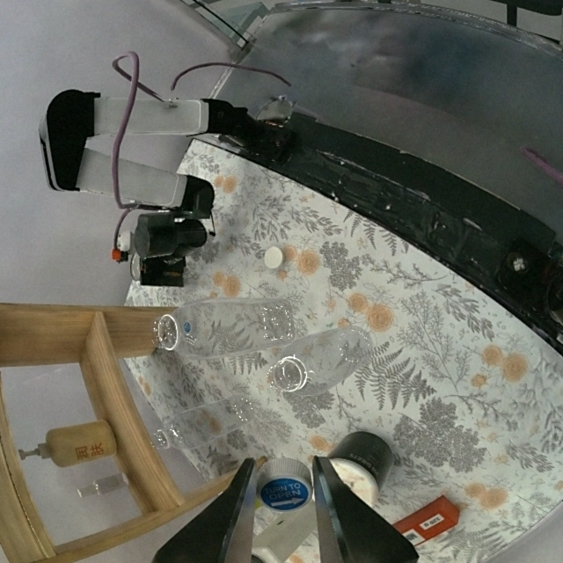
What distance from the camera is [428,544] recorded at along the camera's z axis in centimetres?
28.4

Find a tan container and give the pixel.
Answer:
(86, 445)

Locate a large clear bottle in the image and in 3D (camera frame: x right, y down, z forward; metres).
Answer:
(215, 328), at (-0.075, 0.054, 0.311)

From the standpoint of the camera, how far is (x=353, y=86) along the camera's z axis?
1.412 feet

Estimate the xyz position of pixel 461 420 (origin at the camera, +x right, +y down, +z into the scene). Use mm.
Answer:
(254, 197, 305)

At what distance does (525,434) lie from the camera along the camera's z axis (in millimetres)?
246

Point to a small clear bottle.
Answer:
[211,423]

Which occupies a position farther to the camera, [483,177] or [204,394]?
[204,394]

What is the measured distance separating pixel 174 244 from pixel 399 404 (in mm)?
426

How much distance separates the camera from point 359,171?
419mm

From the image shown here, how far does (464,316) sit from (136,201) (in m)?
0.494

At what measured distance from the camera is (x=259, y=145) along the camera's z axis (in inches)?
19.99

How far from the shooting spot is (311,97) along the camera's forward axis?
0.479 m

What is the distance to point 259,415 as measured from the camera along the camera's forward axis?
1.614ft

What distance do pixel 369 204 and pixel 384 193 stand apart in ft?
0.102

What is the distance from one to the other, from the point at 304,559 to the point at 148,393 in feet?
2.007

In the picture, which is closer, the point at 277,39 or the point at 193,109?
the point at 193,109

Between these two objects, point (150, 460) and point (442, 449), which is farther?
point (150, 460)

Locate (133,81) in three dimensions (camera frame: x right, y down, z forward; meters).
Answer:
(-0.119, -0.161, 0.163)

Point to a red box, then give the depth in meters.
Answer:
[432, 514], 0.268 meters

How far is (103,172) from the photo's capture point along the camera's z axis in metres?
0.297
